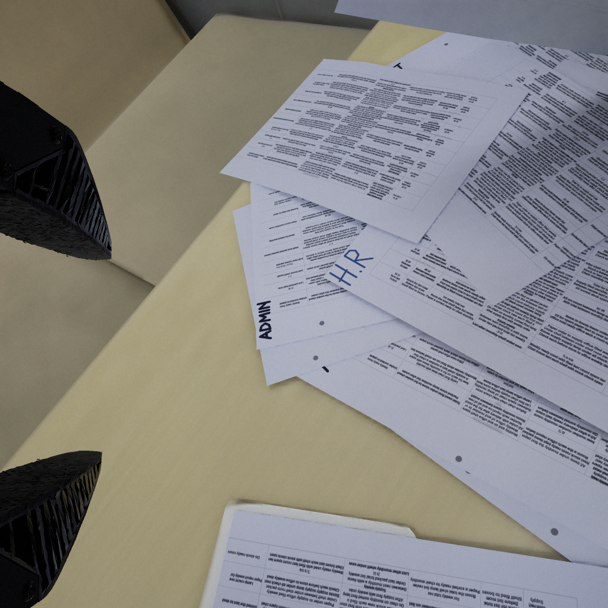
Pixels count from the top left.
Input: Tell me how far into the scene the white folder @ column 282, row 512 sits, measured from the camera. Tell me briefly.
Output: About 40.1 centimetres.
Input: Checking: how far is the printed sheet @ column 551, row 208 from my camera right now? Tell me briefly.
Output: Around 45.7 centimetres.
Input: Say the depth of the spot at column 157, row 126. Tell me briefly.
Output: Around 126.6 centimetres.
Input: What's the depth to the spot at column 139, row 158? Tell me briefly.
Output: 122.1 centimetres from the camera.
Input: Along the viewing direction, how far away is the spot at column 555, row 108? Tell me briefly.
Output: Looks like 51.4 centimetres.
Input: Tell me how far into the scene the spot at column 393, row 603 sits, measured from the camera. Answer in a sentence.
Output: It's 35.1 centimetres away.
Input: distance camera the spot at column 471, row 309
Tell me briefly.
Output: About 43.1 centimetres from the camera.
